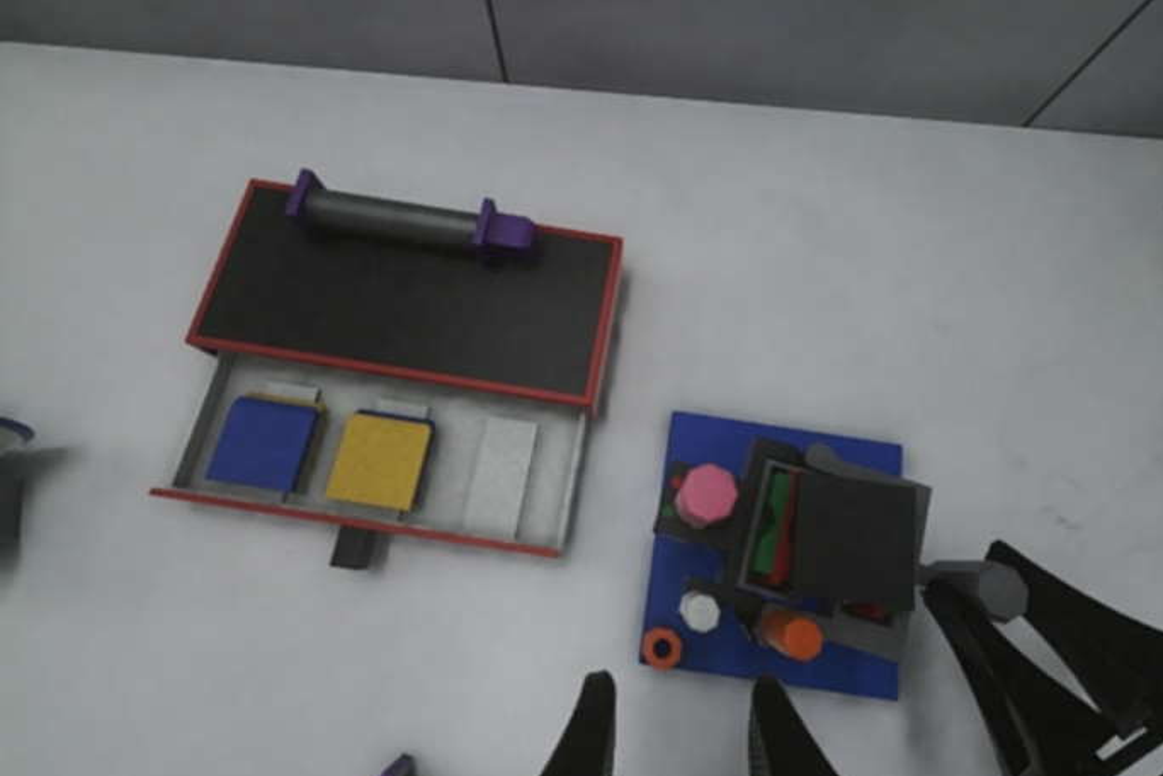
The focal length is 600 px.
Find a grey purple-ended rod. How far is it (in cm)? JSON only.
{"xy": [390, 220], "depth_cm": 33.9}
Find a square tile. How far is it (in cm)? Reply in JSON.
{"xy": [266, 451], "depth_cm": 34.1}
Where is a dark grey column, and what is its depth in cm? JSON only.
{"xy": [859, 540], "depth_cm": 22.7}
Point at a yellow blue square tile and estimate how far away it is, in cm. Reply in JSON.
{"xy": [395, 462], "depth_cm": 34.4}
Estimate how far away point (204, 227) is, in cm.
40.4
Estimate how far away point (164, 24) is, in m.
0.417
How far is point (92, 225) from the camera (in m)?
0.400
